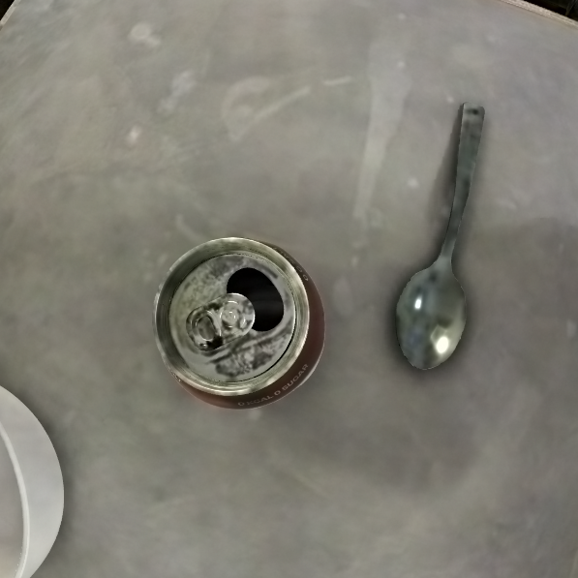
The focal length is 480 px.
For this image, determine the depth of point [276, 310]. [inches] Use a full sentence.
The distance between the lens and point [276, 310] is 11.1 inches.

How far do you reckon point [276, 310] is from the silver spoon near [434, 290] in inches? Use a full sentence.
Taking depth into account, point [276, 310] and the silver spoon near [434, 290] are 3.7 inches apart.

is the camera less than 5.3 inches away from the silver spoon near [434, 290]
no

What's the camera depth reading for point [194, 119] in inches? Use a full sentence.
The distance between the lens and point [194, 119] is 12.3 inches.

How far from the camera would you say point [254, 61] is in inches? Use a full sentence.
Point [254, 61] sits 12.5 inches from the camera.

Checking: how far is point [12, 187] from my camera right now in inches? Use a full sentence.
The distance from the camera to point [12, 187] is 12.4 inches.

Please report the distance between the lens and point [530, 16]. [inches] Use a full sentence.
Seen from the camera, point [530, 16] lies at a depth of 12.3 inches.

Could you estimate how far point [244, 202] is from the camera in inches? Use a full sentence.
The depth at point [244, 202] is 11.8 inches.

